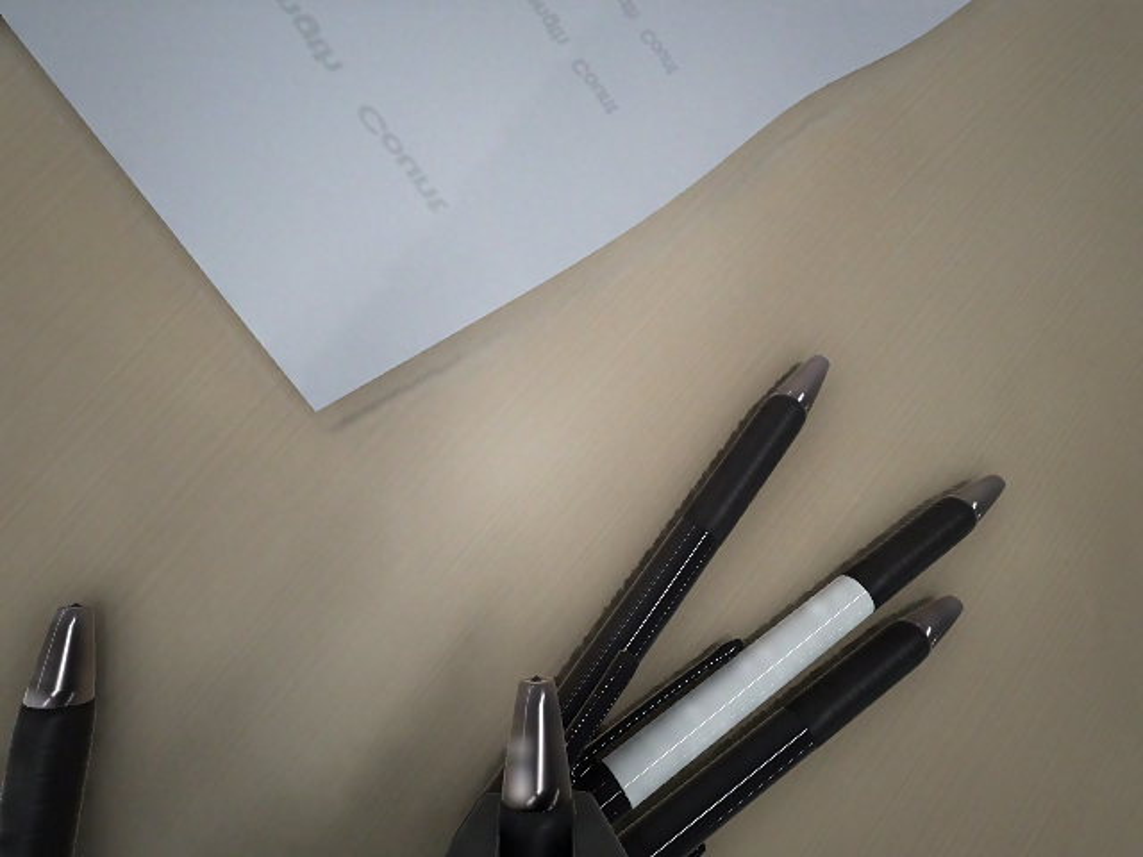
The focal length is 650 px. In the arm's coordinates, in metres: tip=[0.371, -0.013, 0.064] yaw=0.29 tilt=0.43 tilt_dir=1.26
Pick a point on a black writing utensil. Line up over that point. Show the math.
Black writing utensil: at (615, 666)
Going straight down, the gripper lands at: (493, 742)
Offset right in the picture ≈ 0.021 m
Offset up in the picture ≈ 0.017 m
Picture right, in the arm's axes = (cos(yaw), sin(yaw)) = (cos(0.29), sin(0.29)) = (0.958, 0.286)
Picture up, in the arm's axes = (-sin(yaw), cos(yaw)) = (-0.286, 0.958)
Move = offset right · picture right + offset up · picture up = 0.021 · (0.958, 0.286) + 0.017 · (-0.286, 0.958) = (0.015, 0.022) m
Goal = tip + move = (0.371, -0.013) + (0.015, 0.022) = (0.386, 0.009) m
Distance to move = √(0.015² + 0.022²) = 0.027 m
Lined up already (within 0.02 m)? 0.027 ≥ 0.02, so no
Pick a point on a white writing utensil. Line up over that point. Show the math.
White writing utensil: at (931, 532)
Going straight down, the gripper lands at: (493, 742)
Offset right in the picture ≈ 0.104 m
Offset up in the picture ≈ 0.041 m
Picture right, in the arm's axes = (cos(yaw), sin(yaw)) = (cos(0.29), sin(0.29)) = (0.958, 0.286)
Picture up, in the arm's axes = (-sin(yaw), cos(yaw)) = (-0.286, 0.958)
Move = offset right · picture right + offset up · picture up = 0.104 · (0.958, 0.286) + 0.041 · (-0.286, 0.958) = (0.088, 0.069) m
Goal = tip + move = (0.371, -0.013) + (0.088, 0.069) = (0.459, 0.056) m
Distance to move = √(0.088² + 0.069²) = 0.112 m
Lined up already (within 0.02 m)? 0.112 ≥ 0.02, so no
